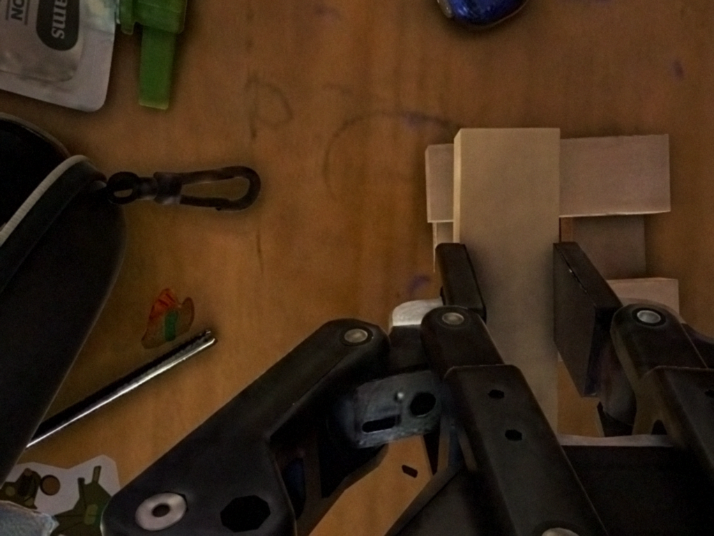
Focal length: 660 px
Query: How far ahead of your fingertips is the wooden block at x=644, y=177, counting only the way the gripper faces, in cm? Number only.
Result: 5.0
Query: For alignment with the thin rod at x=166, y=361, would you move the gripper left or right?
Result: left
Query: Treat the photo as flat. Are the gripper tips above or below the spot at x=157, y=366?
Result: Above
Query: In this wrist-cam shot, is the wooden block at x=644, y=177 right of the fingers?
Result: Yes
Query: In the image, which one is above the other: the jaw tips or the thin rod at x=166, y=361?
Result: The jaw tips
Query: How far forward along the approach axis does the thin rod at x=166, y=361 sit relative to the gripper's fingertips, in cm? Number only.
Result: 4.6
